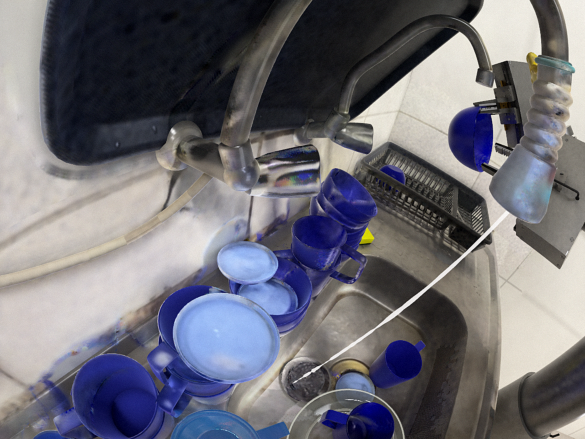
Determine the distance from point (380, 379) to the black dish rack near (464, 235).

43.4 cm

Tell me the distance from the viewpoint to the black dish rack near (464, 235).

57.3 cm

Checking: how far is point (305, 133) from my camera right now?

34.7 cm

Find out if point (473, 125) is farther than 10 cm from the camera

yes

How much distance lies between point (305, 133) and point (268, 15), point to point?

23.6 cm

How much depth separates point (268, 15) from point (297, 329)?

29.3 cm

Which is farther out, point (429, 432) or point (380, 379)?

point (380, 379)

what's the real distance point (429, 432) to point (473, 125)

47.8 cm

